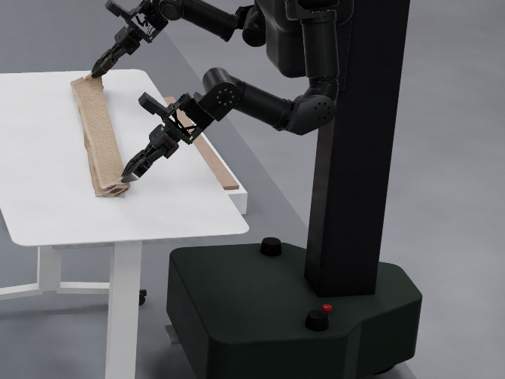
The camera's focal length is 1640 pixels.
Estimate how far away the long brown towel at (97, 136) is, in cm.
455.0
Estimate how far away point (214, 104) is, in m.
4.09
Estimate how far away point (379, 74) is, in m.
4.50
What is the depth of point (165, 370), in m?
5.00
